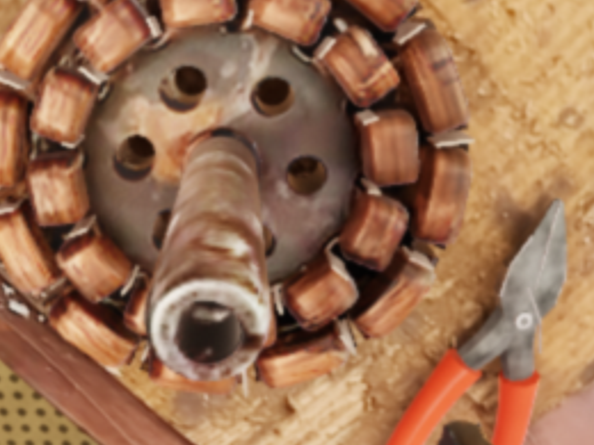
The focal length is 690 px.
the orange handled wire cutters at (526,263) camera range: 23 centimetres.
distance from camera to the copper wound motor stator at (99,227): 18 centimetres.
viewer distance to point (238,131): 17 centimetres.
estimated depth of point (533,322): 23 centimetres.
